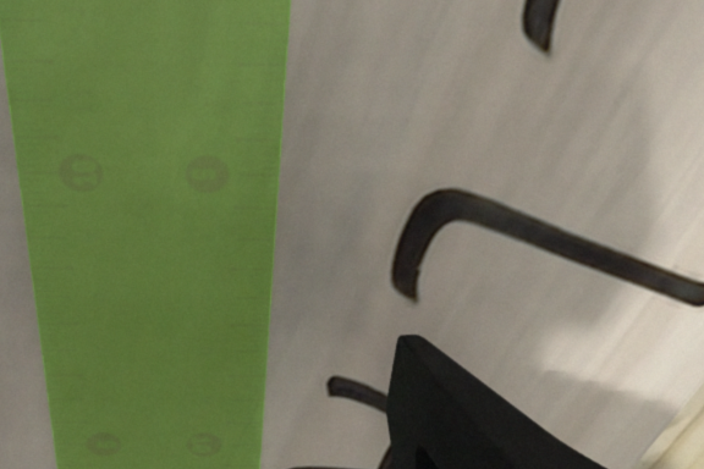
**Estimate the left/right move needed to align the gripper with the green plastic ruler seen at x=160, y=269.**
Best guess: 0.3 centimetres to the left.

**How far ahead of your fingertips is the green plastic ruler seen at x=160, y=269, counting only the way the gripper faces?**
1.0 centimetres from the fingertips.

